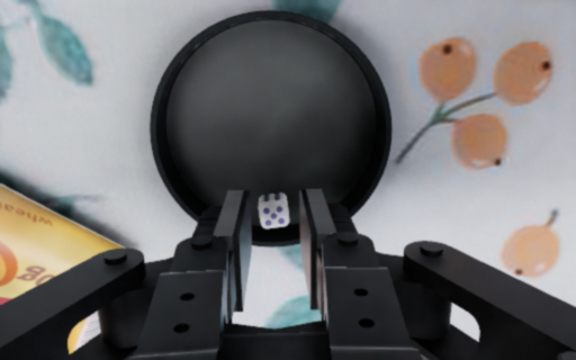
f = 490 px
nearer jaws the white die seen at <270, 217> vs the surface at <561, 119>: white die seen at <270, 217>
gripper line to the surface at <449, 151>, vertical (wrist cam) (centimeters; use signs: + is up): 1.3
the surface at <210, 30> vertical offset from gripper line, end-effector frame (centimeters; use signs: + is up): 5.8
remaining TCP advance to the surface at <449, 151> (centimeters): 4.0
